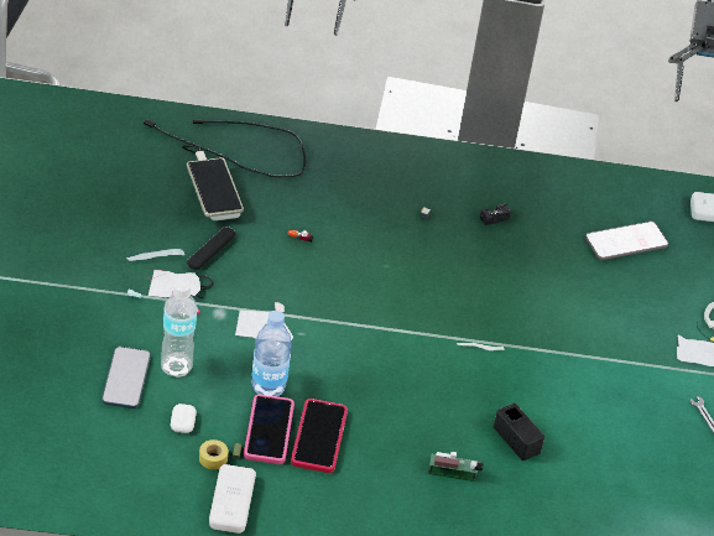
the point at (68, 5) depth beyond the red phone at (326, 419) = 2.07 m
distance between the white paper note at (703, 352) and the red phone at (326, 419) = 0.81 m
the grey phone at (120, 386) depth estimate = 4.23 m
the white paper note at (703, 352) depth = 4.48 m
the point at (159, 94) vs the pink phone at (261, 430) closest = the pink phone at (261, 430)
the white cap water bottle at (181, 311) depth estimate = 4.15 m
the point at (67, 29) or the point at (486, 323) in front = the point at (486, 323)
